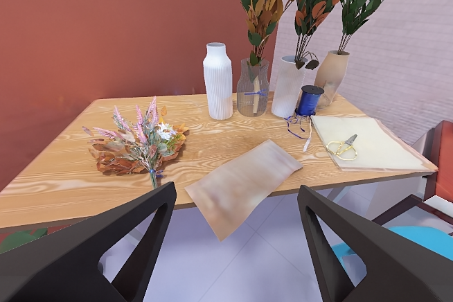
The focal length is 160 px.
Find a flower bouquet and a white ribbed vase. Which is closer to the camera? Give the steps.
Flower bouquet: pixel (165, 150), depth ≈ 41.7 cm
White ribbed vase: pixel (217, 107), depth ≈ 59.4 cm
Compare the depths: 41.7 < 59.4
Answer: flower bouquet
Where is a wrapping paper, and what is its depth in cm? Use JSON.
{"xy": [235, 192], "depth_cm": 39.2}
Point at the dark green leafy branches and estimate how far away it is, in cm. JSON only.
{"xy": [351, 14], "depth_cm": 51.5}
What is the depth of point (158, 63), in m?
0.863
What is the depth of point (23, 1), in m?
0.499
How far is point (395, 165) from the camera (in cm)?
47.7
